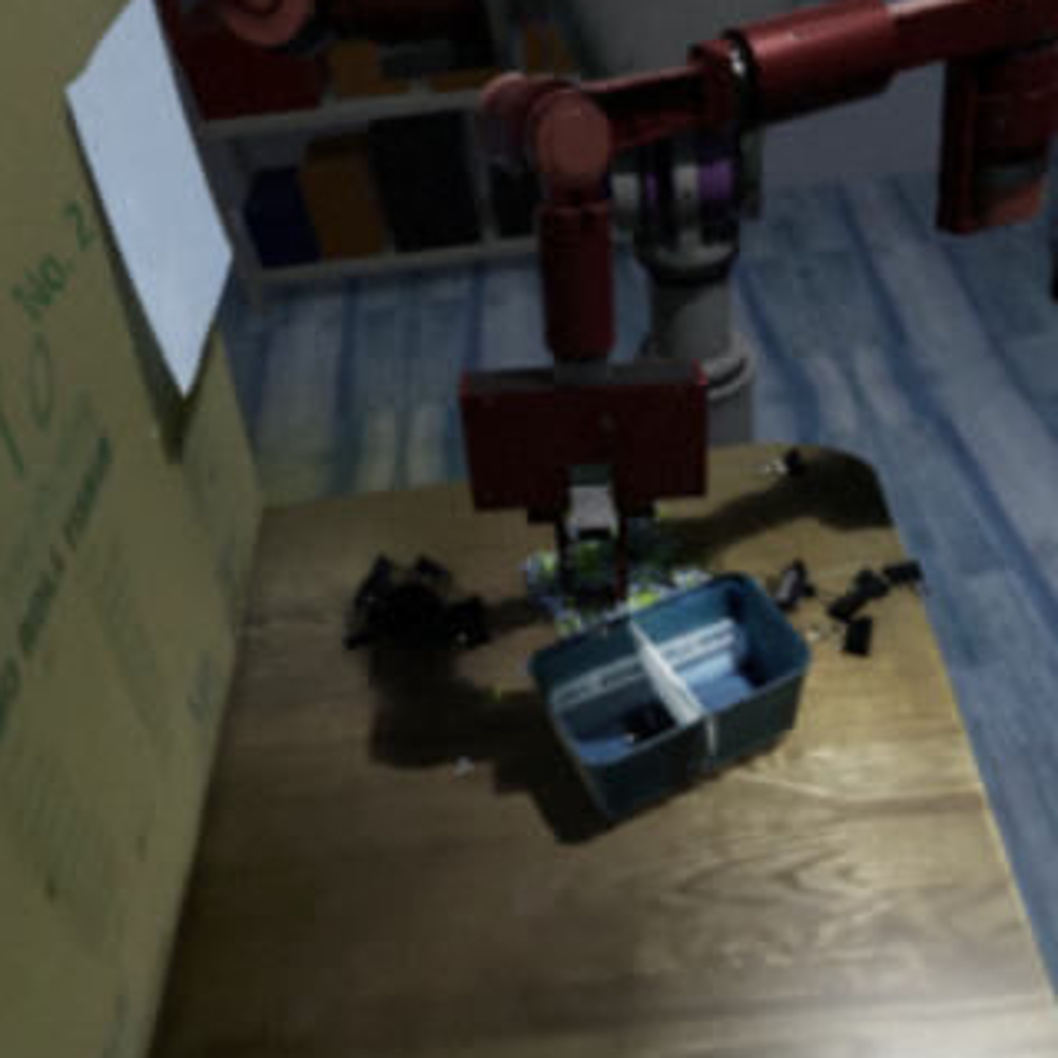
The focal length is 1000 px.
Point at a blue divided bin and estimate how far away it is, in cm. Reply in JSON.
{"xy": [727, 698], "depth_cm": 90.2}
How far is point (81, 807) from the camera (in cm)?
62.5
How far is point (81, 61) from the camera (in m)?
0.636
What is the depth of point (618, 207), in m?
1.071
